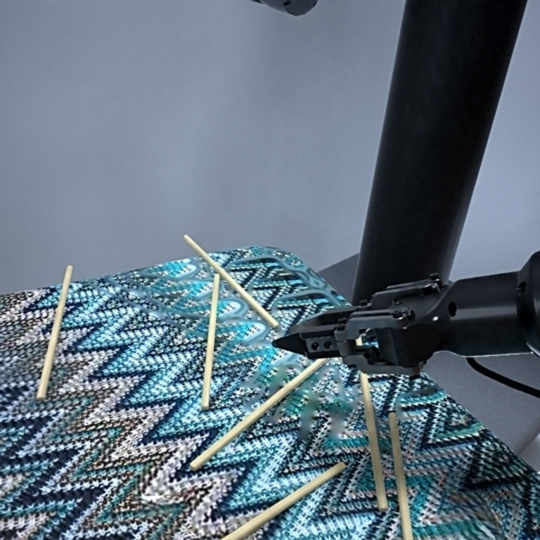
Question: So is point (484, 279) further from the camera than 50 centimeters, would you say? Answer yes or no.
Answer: no

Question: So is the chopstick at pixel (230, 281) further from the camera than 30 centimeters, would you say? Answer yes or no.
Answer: yes

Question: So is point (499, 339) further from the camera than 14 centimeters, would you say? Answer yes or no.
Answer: yes

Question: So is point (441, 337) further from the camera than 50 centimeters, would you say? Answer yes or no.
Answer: no

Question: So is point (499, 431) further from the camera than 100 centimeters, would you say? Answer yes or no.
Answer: no

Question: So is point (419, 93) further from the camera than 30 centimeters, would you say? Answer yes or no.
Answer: yes

